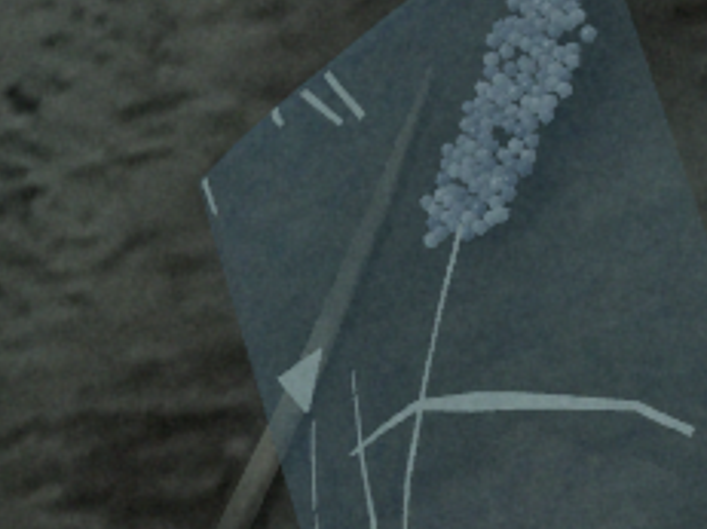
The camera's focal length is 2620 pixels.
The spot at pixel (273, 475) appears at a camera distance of 291 millimetres.
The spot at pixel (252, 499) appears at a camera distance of 290 millimetres.
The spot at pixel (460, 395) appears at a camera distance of 266 millimetres.
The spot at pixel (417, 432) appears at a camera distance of 269 millimetres.
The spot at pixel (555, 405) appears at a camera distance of 259 millimetres.
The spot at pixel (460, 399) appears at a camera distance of 266 millimetres.
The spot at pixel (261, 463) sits 291 millimetres from the camera.
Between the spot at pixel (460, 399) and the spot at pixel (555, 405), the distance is 12 millimetres.
